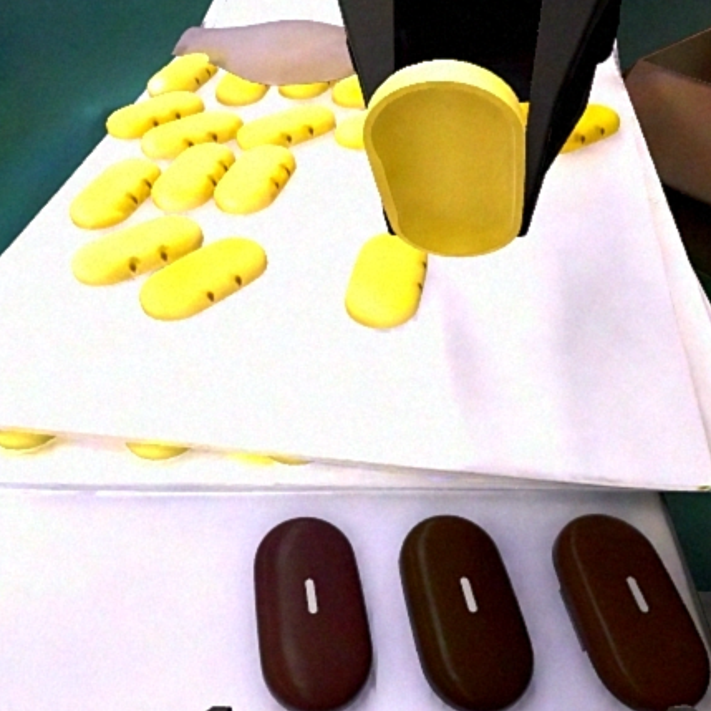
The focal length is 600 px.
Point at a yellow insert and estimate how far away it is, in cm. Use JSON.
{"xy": [459, 179], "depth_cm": 18.8}
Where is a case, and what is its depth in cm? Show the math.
Location: (459, 557)
Edges: (412, 631), (517, 600)
Size in pixels = √((517 - 412)² + (631 - 600)²) = 109 px
True size ≈ 4.5 cm
Depth = focal length × true size / size in pixels = 600 × 4.5 / 109 = 24.8 cm
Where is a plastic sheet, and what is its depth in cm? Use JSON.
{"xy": [279, 43], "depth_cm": 55.1}
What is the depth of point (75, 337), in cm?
33.3
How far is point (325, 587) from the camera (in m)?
0.248
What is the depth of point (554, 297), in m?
0.340
